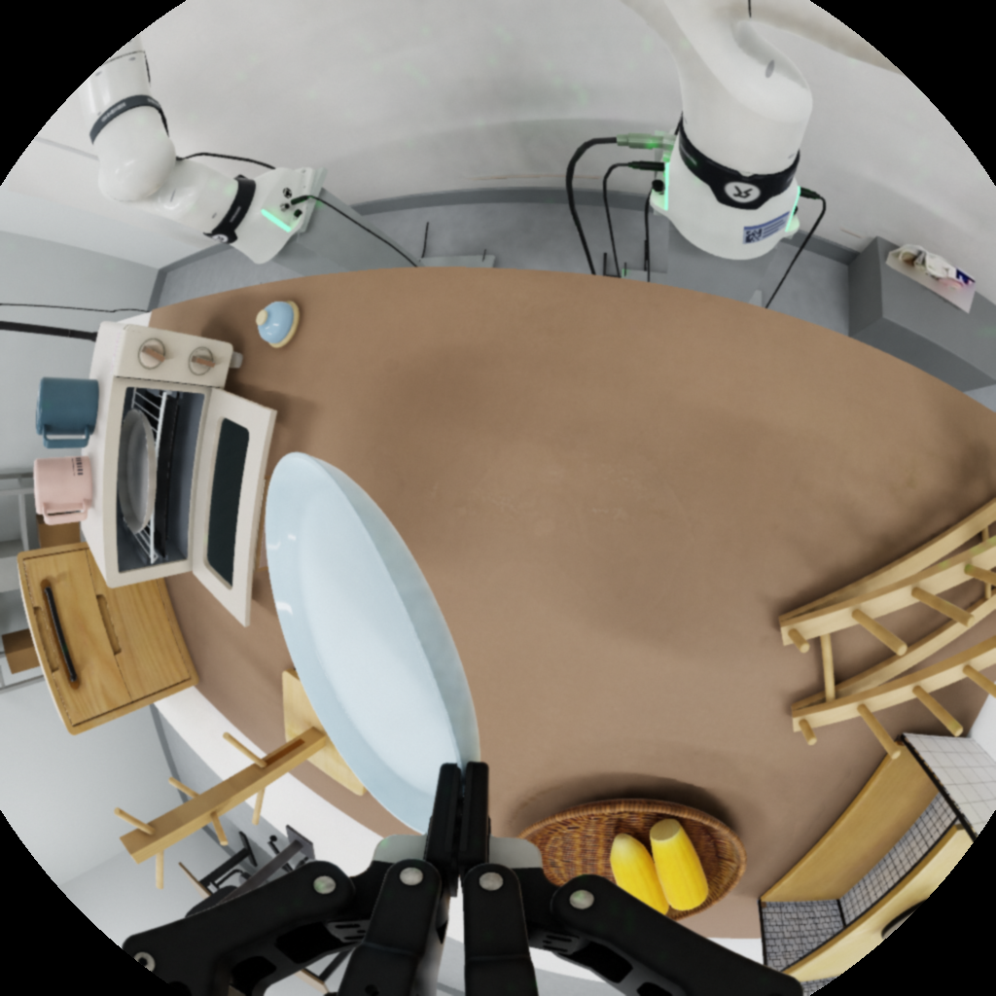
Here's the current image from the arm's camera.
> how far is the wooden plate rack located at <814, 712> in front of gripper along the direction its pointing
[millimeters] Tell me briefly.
About 125mm along the axis.
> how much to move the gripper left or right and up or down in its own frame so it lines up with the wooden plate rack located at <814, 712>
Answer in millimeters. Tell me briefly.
The gripper should go 288mm right and 120mm down.
